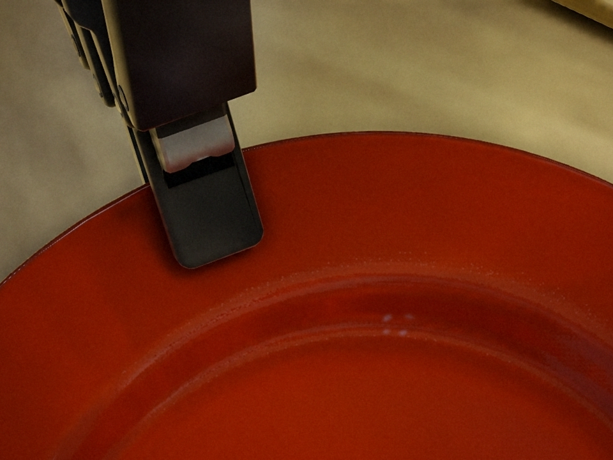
[request] So how far away from us is point (0, 354) in this picture? [centimeters]
[reply] 32.7 cm
[request] what's the real distance point (324, 452) to point (98, 285)
[centimeters]
[reply] 6.9 cm
[request] Say the depth of point (95, 371). [centimeters]
[reply] 33.4 cm
[request] How far off is point (331, 420) from whoever took this picture? [centimeters]
[reply] 35.0 cm
[request] Give an estimate of the distance between point (331, 420) and point (0, 354). [centimeters]
[reply] 8.2 cm
[request] What's the distance to point (267, 284) from the camera position? [centimeters]
[reply] 34.4 cm
[request] Kindly provide the distance between point (435, 347) and point (95, 371). [centimeters]
[reply] 8.6 cm
